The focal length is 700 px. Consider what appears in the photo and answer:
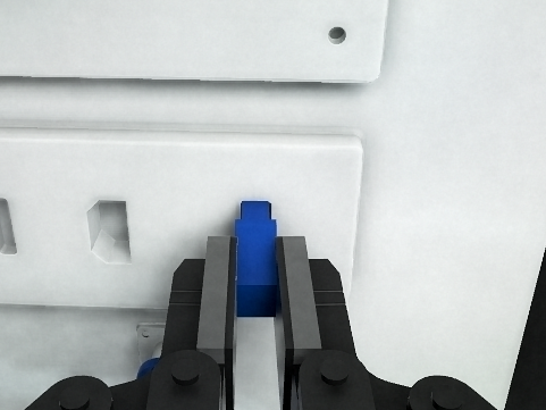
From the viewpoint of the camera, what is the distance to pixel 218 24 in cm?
15.0

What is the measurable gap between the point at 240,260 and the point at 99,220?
0.051 m

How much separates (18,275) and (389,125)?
0.339 feet

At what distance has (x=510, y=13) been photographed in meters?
0.156

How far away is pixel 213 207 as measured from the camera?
17.2cm

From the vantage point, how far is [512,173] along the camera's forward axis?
0.575ft

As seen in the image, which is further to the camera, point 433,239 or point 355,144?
point 433,239

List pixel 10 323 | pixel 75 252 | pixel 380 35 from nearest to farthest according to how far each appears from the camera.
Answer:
pixel 380 35 → pixel 75 252 → pixel 10 323

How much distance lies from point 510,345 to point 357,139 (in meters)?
0.081

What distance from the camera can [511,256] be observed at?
0.614 ft

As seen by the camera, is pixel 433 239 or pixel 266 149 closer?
pixel 266 149

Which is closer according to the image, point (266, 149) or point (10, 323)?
point (266, 149)

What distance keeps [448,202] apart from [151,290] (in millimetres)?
80

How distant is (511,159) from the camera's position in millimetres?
173

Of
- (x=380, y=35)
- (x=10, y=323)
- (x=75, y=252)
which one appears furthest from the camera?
(x=10, y=323)

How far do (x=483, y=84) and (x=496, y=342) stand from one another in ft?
0.255

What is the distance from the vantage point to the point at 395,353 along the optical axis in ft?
0.670

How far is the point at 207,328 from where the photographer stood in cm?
13.1

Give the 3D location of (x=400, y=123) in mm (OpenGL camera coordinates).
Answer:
(30, 19, -169)

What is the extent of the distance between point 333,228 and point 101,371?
0.088 m

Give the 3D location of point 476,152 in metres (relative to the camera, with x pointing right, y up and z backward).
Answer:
(0.049, 0.013, -0.173)

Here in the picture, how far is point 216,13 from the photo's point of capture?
0.149 m

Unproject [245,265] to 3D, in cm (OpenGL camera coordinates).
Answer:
(-0.6, -1.3, -15.3)
